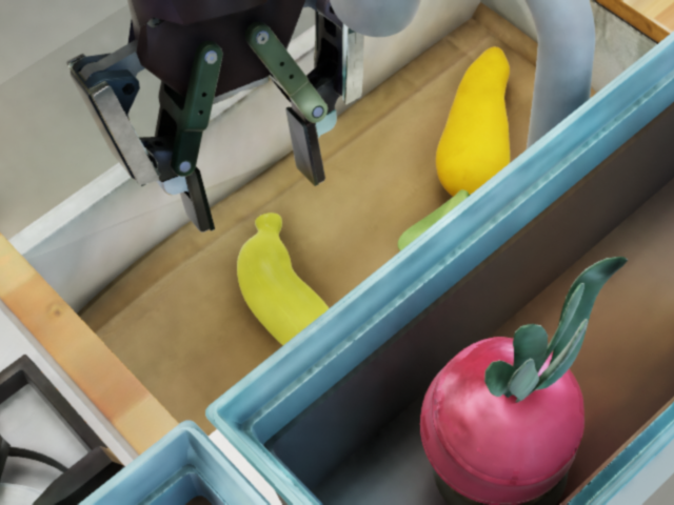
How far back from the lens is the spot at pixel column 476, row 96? approximately 72.8 cm
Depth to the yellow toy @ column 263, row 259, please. approximately 67.2 cm
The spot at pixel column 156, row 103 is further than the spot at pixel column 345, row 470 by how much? approximately 98.7 cm
